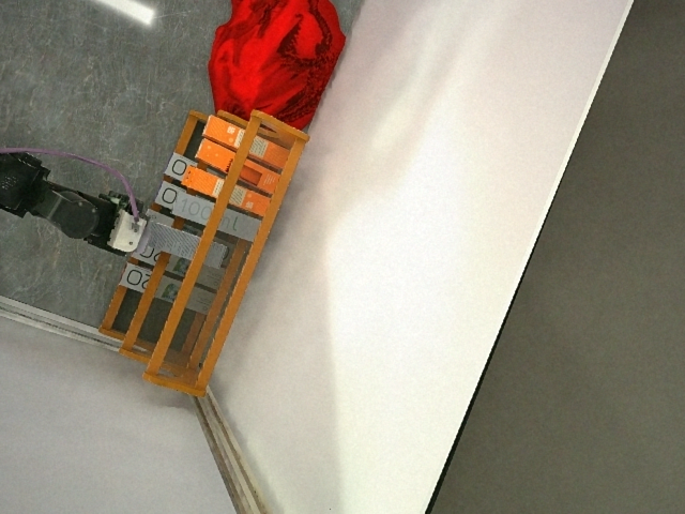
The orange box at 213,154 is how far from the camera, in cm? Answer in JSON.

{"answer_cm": 117}

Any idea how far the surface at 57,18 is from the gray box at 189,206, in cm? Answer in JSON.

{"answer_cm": 47}

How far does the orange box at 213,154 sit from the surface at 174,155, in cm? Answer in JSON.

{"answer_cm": 14}

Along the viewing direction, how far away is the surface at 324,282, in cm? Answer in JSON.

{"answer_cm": 96}

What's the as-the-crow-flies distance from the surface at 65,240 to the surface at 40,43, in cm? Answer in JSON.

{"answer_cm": 38}

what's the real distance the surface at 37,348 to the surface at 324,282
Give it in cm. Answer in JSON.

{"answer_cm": 57}

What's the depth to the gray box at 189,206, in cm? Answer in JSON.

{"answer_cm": 116}

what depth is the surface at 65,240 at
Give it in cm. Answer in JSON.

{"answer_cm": 128}

